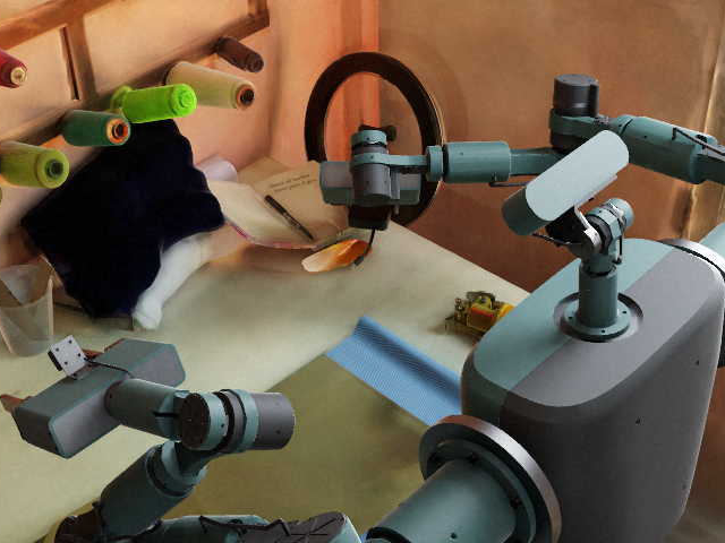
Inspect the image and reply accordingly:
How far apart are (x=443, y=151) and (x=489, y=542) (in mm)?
717

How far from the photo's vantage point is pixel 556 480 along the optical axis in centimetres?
118.5

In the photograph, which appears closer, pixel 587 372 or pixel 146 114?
pixel 587 372

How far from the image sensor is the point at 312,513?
1.569m

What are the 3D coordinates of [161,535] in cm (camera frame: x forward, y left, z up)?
(123.3, 20.3, -26.7)

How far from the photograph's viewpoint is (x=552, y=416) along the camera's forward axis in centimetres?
115.0

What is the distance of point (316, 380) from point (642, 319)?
62.7 centimetres

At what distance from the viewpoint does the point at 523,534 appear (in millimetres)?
1175

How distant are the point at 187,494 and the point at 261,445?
0.112 metres

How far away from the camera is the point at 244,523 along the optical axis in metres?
1.156

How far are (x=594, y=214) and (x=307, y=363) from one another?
0.705m

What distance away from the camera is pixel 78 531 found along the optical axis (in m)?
1.261

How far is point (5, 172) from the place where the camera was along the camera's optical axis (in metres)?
1.737

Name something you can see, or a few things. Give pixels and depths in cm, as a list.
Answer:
- blue fabric [418, 377]: 176.6 cm
- beige thread cone [206, 84]: 189.5 cm
- yellow electric cloth cutter [483, 308]: 182.5 cm
- long cardboard strip [7, 299]: 177.6 cm
- ring light [426, 103]: 200.4 cm

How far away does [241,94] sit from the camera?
185.7 cm

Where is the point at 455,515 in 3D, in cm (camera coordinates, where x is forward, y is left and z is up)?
(113.1, -8.7, -22.6)
